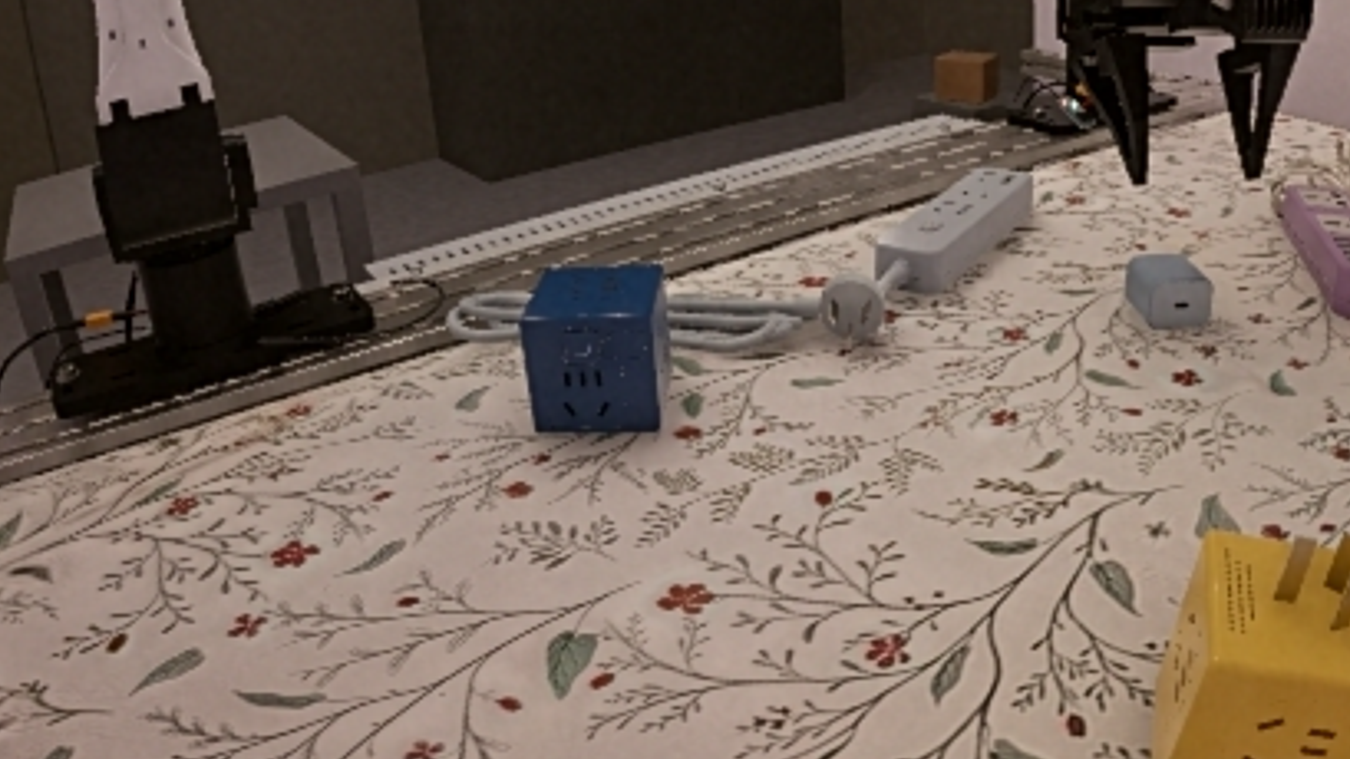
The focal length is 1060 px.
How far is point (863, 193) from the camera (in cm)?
78.6
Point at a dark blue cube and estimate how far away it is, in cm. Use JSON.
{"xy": [589, 328], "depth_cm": 45.5}
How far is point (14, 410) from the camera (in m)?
0.576
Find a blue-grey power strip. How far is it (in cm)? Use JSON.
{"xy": [922, 259], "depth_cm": 57.4}
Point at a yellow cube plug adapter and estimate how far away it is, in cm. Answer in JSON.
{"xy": [1265, 658], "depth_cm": 21.6}
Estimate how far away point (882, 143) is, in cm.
89.4
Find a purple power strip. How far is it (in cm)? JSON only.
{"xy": [1338, 239], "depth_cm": 53.2}
